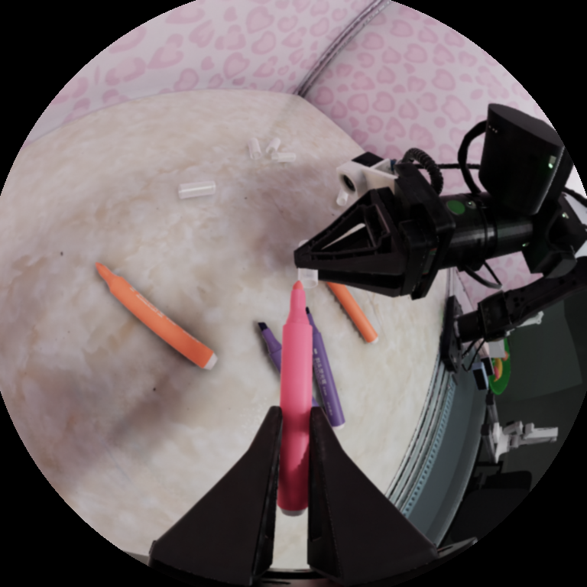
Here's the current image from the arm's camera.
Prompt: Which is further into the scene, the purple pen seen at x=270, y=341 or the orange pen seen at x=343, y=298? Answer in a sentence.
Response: The orange pen sits farther back.

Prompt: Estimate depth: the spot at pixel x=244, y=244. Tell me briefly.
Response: Somewhere near 20.0 cm.

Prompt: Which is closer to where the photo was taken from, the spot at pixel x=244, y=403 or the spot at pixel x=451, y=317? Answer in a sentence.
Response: The spot at pixel x=244, y=403 is the nearer one.

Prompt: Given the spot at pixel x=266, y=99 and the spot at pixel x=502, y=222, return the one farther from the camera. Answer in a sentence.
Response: The spot at pixel x=266, y=99 sits farther back.

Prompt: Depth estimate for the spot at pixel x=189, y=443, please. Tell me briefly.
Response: Looks like 11.9 cm.

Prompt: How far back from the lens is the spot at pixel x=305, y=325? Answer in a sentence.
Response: It's 10.0 cm away.

